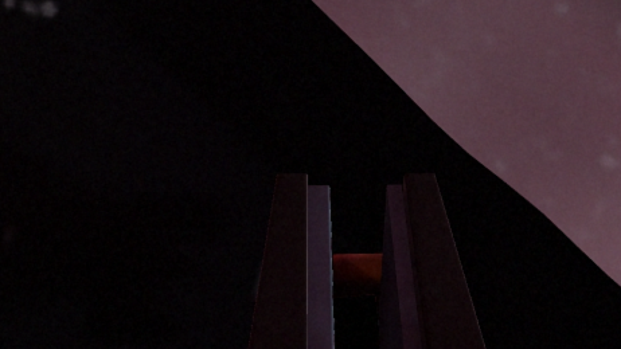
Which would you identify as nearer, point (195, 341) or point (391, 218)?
point (391, 218)

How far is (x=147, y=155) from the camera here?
17.0cm

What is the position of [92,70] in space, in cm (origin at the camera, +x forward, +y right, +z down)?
(17.2, -3.9, -1.9)

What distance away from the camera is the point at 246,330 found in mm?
166

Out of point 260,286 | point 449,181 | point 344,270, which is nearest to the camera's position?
point 260,286

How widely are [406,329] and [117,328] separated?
0.07m

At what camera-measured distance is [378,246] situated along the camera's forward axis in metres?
0.17

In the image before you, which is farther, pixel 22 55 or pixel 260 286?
pixel 22 55

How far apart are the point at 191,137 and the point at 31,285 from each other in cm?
3.8

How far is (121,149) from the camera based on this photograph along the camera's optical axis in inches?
6.70

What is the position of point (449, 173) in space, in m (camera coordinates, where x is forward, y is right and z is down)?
(0.170, 0.024, 0.000)

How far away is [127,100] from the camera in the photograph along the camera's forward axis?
0.17 metres

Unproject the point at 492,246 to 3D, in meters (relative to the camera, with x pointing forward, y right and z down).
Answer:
(0.168, 0.032, 0.013)

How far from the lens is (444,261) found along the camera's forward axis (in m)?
0.12

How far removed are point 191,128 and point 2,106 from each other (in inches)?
1.33

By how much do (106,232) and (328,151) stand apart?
0.135 feet

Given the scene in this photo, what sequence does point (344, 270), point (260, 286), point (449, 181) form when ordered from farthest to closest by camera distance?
point (449, 181) > point (344, 270) > point (260, 286)

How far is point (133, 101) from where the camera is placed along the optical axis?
17.2 centimetres

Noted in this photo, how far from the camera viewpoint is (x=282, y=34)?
6.82 inches

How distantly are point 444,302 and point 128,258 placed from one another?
0.07 m

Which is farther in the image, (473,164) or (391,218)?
(473,164)

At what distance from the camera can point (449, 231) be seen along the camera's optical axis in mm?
122
